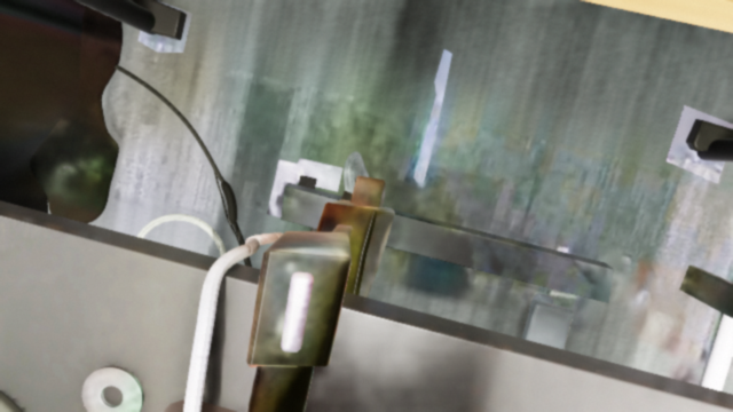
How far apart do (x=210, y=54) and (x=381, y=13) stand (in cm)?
33.8

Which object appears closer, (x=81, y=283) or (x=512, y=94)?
(x=81, y=283)

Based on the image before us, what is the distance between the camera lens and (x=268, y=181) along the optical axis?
3.344 ft

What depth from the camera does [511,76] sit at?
0.968m

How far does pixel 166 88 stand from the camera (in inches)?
39.79

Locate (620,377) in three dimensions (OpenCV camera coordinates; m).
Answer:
(0.080, 0.054, 0.164)

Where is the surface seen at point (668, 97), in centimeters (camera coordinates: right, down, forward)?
(55.7, -20.0, 95.6)

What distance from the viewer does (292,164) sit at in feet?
3.319

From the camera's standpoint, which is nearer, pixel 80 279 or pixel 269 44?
pixel 80 279

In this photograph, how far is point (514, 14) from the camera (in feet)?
3.134

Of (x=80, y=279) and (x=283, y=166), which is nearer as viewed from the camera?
(x=80, y=279)

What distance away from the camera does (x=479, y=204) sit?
39.33 inches

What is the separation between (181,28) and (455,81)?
1.733ft

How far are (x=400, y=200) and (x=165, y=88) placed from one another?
1.666 ft

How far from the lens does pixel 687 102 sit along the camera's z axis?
3.131 feet

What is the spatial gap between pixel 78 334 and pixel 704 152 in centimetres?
105.2

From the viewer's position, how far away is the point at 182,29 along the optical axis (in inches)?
38.88
